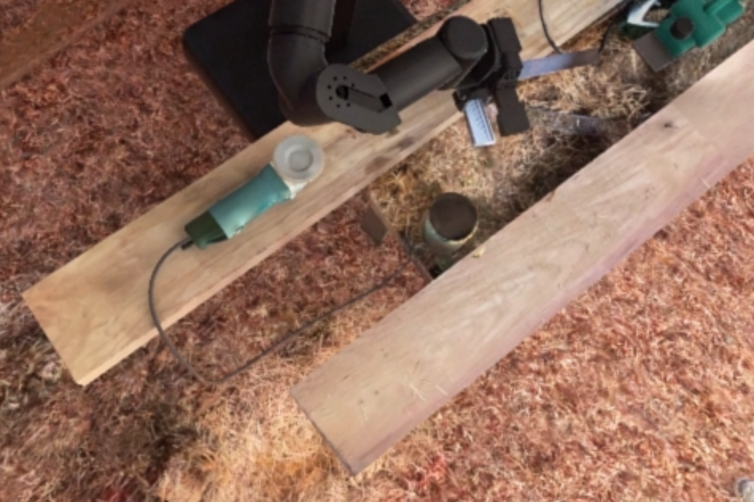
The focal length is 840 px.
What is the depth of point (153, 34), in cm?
240.8
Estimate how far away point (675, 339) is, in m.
2.43
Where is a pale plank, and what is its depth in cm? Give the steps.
Location: (648, 169)
Endpoints: (601, 154), (659, 230)
Span in pixels = √((659 − 601)² + (230 − 154)²) = 96 px
Actual span ≈ 18.2 cm
Distance = focal length × actual span ÷ span in pixels = 840 × 18.2 ÷ 96 = 159.2 cm
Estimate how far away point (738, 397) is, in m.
2.42
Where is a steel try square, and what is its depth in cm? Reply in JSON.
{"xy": [551, 67], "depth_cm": 161.8}
